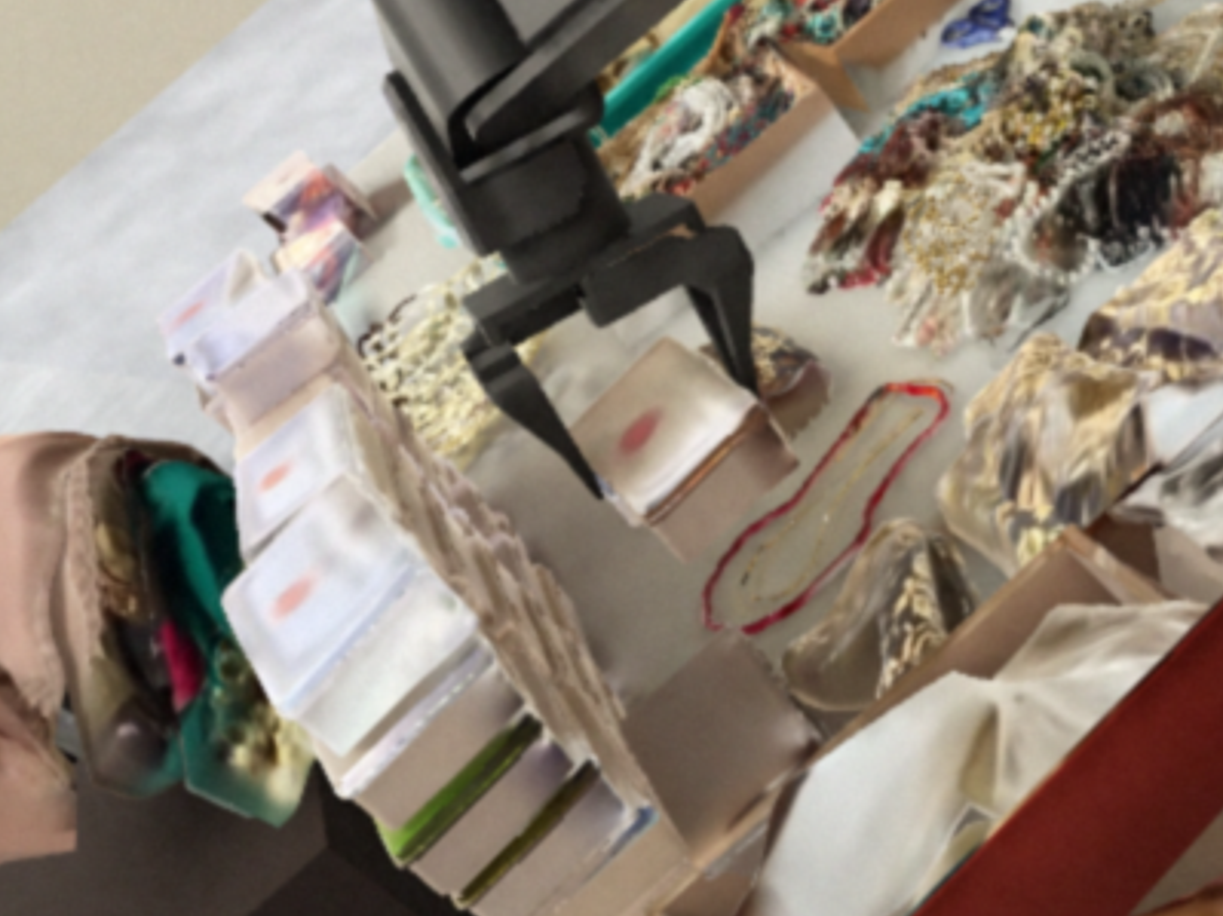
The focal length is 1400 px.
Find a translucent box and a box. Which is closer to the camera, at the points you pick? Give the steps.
Translucent box: pixel (688, 461), depth ≈ 57.0 cm
Box: pixel (436, 837), depth ≈ 49.5 cm
Compare the depths: 49.5 < 57.0
Closer: box
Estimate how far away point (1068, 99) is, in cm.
85.6
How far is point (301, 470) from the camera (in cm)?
59.4
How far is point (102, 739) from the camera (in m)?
1.185
